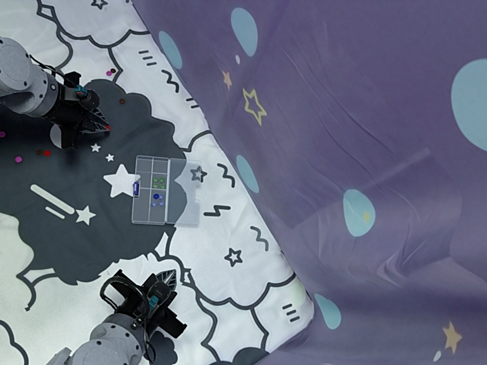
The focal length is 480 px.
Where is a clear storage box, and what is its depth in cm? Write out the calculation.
Location: (178, 198)
Edge pixels: (165, 222), (168, 158)
Size in the image = sqrt((168 - 165)^2 + (222 - 158)^2) = 64 px
Actual size: about 12.9 cm
Depth = focal length * actual size / size in the image = 480 * 12.9 / 64 = 96.8 cm
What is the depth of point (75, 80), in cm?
84.6
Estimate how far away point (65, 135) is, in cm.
82.7
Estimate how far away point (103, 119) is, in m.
0.91
